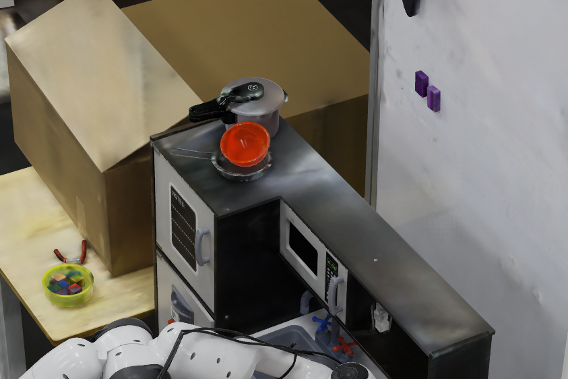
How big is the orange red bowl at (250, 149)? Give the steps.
Physical size ~ 10.6 cm
Opposite edges: (220, 144), (269, 144)
Size in the image = 269 - 220 = 49 px
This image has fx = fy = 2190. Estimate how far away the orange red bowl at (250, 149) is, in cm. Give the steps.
Distance from the camera = focal length * physical size / size in the image = 2190 * 10.6 / 49 = 473.8 cm
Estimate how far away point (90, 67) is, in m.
5.258
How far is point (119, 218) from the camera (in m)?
5.137
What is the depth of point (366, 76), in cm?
531.2
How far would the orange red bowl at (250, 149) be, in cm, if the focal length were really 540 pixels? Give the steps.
Distance from the camera = focal length * physical size / size in the image = 540 * 10.6 / 49 = 116.8 cm
